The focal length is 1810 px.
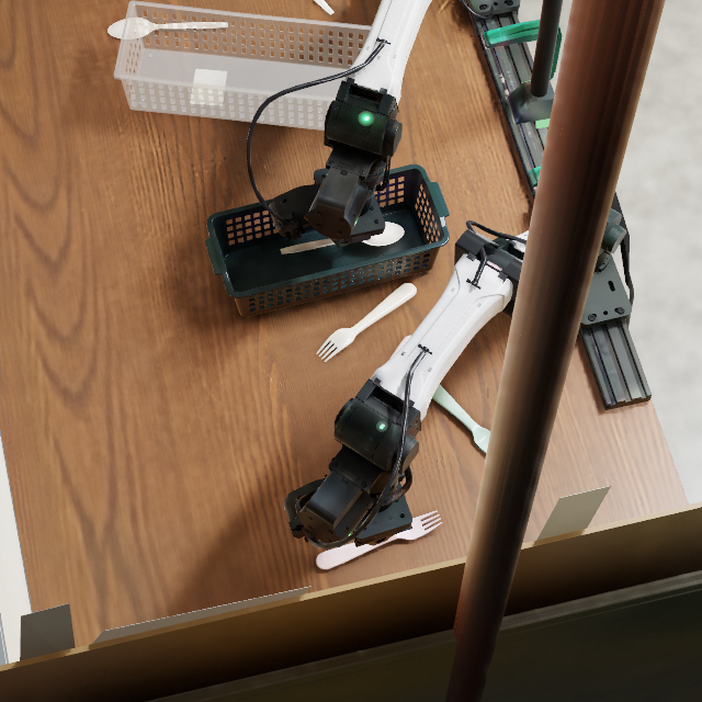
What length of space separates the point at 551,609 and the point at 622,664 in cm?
23.9

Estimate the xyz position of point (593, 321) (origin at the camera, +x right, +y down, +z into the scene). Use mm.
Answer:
(307, -37, 2289)

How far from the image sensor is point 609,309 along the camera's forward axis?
2.297 metres

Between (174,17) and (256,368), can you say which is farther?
(174,17)

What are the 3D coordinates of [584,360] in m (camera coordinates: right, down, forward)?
(0.297, 0.012, 2.311)

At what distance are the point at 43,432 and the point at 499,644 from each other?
0.787m

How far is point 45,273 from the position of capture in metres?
2.361

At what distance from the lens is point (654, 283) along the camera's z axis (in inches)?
126.39

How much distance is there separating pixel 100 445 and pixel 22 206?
36.9 centimetres

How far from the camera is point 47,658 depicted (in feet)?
4.936

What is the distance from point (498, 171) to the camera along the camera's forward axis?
2.438 meters

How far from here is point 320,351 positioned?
7.588 ft

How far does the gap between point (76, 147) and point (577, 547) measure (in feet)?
3.696

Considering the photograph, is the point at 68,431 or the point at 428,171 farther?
the point at 428,171

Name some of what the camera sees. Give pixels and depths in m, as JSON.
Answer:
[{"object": "white fork", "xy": [389, 304], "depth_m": 2.335}, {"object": "translucent white basket", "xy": [171, 77], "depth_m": 2.500}]

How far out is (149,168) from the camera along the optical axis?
2.435 meters

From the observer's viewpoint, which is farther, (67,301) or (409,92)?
(409,92)

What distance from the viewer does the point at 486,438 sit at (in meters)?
2.256
